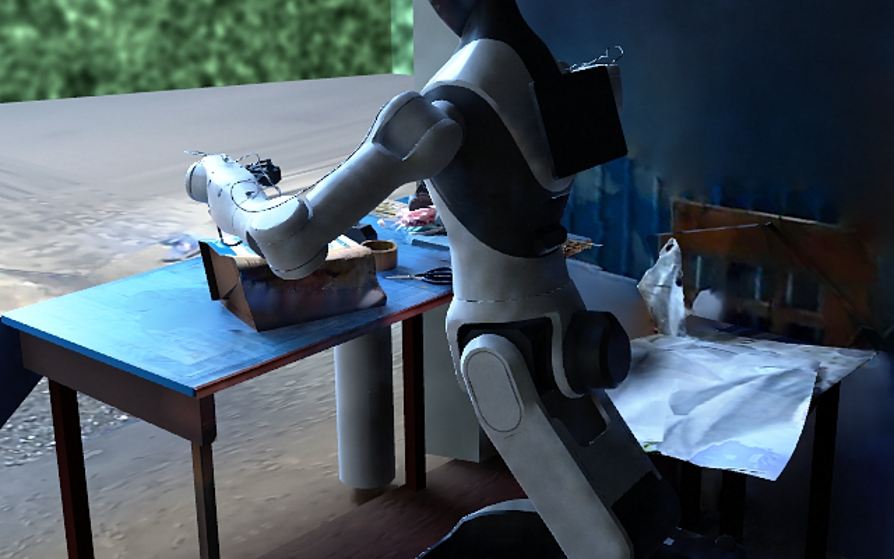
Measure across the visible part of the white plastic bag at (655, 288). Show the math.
Actual span: about 10.5 cm
Edge pixels: (640, 290), (682, 287)
Span in pixels = sqrt((682 - 640)^2 + (290 - 287)^2) = 42 px
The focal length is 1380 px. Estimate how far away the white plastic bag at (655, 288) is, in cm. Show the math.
Distance from the camera = focal length * actual span / span in pixels = 1380 * 10.5 / 42 = 345.0 cm
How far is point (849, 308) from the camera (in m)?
3.202
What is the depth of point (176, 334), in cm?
268.2
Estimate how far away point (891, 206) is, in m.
3.115
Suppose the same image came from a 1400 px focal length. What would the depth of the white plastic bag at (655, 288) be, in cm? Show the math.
Distance from the camera = focal length * actual span / span in pixels = 1400 * 10.5 / 42 = 350.0 cm
